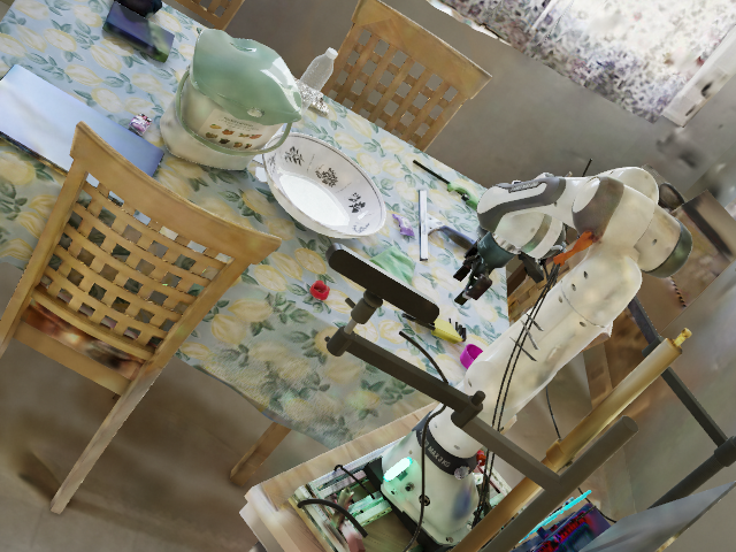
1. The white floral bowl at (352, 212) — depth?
The camera is 2.90 m from the white floral bowl at (352, 212).
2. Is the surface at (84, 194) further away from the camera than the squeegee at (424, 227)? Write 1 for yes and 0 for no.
0
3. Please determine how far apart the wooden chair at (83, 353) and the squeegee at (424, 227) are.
Around 0.92 m.
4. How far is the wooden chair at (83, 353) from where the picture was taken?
About 2.61 m from the camera.
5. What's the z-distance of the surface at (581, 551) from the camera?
I'd estimate 2.10 m.
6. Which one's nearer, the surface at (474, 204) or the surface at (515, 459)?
Looks like the surface at (515, 459).
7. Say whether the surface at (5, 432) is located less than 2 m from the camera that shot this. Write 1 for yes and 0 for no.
0
